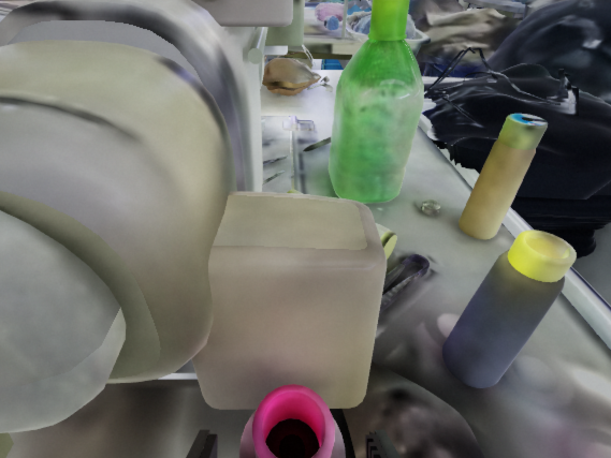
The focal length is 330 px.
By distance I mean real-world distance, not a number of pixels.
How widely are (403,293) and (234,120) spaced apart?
221 millimetres

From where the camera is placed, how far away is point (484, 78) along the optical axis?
0.741m

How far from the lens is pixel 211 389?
0.139m

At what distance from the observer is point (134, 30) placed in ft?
0.337

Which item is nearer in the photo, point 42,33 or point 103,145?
point 103,145

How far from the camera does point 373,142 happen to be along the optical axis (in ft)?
1.109

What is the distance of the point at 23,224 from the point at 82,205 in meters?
0.011

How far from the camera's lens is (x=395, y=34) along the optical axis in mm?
304

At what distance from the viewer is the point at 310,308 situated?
0.357ft

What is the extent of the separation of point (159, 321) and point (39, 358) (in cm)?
2.8

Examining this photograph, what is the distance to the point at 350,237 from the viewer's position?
10.8 cm

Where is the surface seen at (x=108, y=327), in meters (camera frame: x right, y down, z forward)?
(-0.045, 0.022, 0.072)

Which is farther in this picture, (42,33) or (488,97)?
(488,97)

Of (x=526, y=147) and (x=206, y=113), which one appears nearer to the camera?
(x=206, y=113)

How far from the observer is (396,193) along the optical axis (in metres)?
0.390

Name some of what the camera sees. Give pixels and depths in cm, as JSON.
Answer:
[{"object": "green plastic bottle", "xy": [368, 131], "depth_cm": 32.9}, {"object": "tan thread spool", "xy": [486, 216], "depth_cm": 33.6}, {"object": "yellow-topped cylinder", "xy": [486, 318], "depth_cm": 20.0}]

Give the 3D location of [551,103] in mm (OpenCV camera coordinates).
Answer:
(396, -204, 546)

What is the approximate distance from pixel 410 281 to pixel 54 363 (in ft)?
0.890
